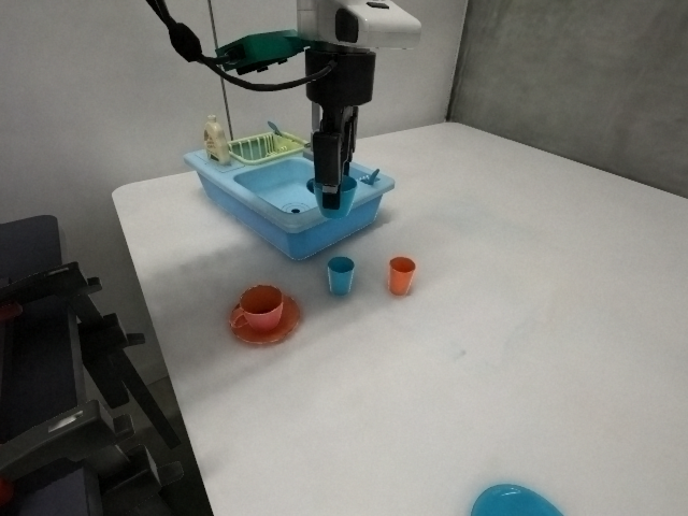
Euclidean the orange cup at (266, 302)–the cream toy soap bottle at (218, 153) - 0.340 m
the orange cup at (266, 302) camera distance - 0.488 m
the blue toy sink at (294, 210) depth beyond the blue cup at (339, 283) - 0.169 m
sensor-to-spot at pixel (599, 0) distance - 0.883 m
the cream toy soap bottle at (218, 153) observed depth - 0.649 m
